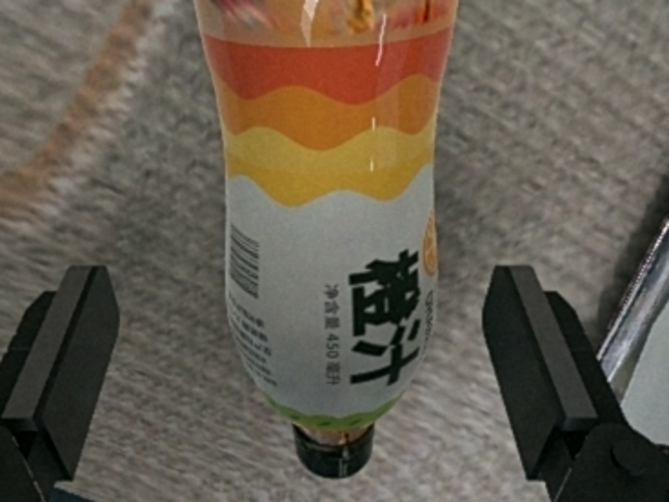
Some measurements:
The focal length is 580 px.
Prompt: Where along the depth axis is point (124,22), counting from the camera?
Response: 17.9 cm

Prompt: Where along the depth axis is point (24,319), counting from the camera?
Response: 11.7 cm

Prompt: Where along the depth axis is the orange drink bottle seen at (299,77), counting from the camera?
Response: 12.6 cm

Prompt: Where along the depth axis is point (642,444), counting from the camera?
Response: 10.0 cm

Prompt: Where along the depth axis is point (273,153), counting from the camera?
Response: 14.2 cm

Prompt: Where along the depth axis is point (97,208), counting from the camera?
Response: 21.6 cm

